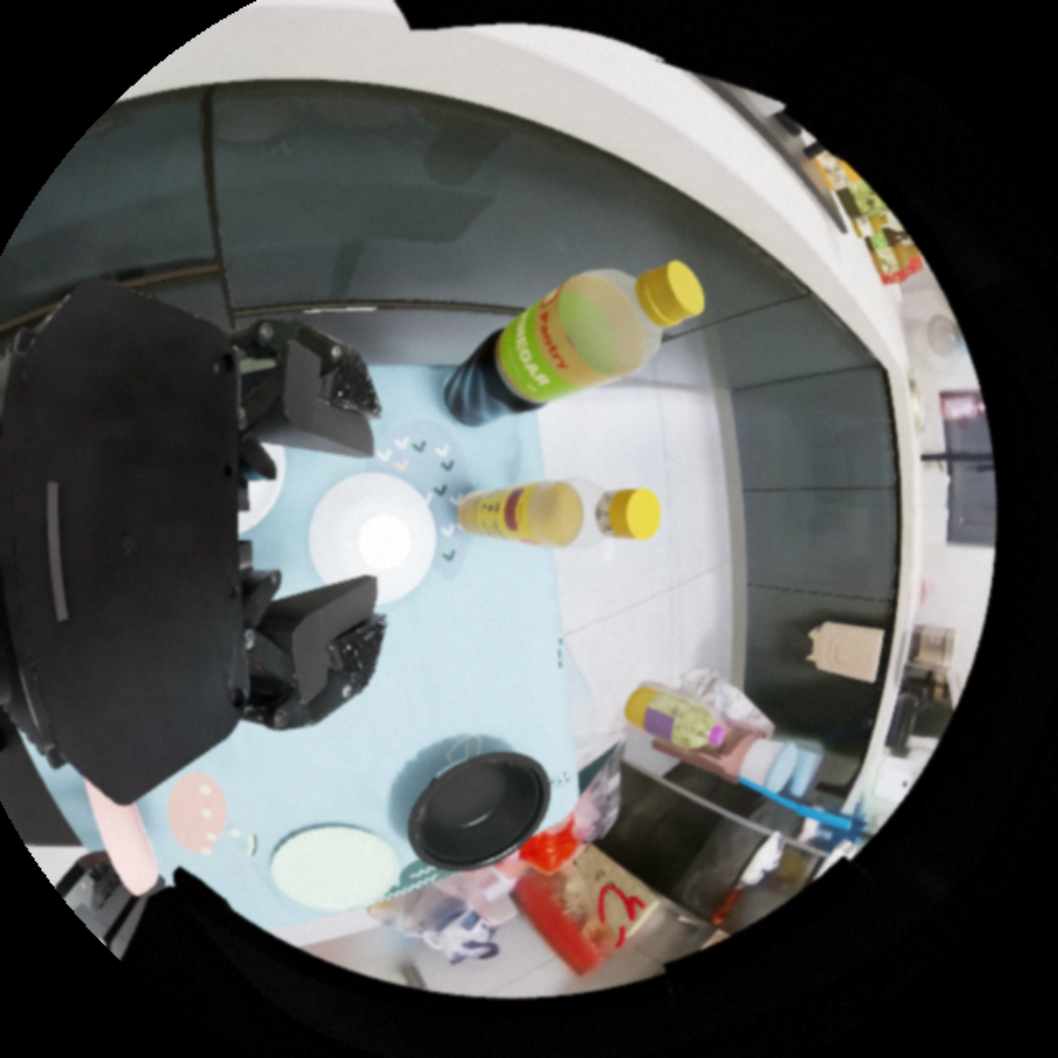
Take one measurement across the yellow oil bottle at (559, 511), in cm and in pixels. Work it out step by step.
Real size ≈ 4.2 cm
Edge pixels: (559, 478), (559, 548)
Size in the image = 548 − 478 = 70 px
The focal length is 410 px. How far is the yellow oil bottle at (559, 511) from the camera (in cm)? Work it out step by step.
Distance from the camera = focal length × real size ÷ size in the image = 410 × 4.2 ÷ 70 = 24.6 cm
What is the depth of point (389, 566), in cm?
29.0
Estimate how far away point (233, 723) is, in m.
0.061
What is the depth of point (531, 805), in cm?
38.0
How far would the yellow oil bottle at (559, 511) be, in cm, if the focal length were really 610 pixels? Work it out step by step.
Distance from the camera = focal length × real size ÷ size in the image = 610 × 4.2 ÷ 70 = 36.6 cm
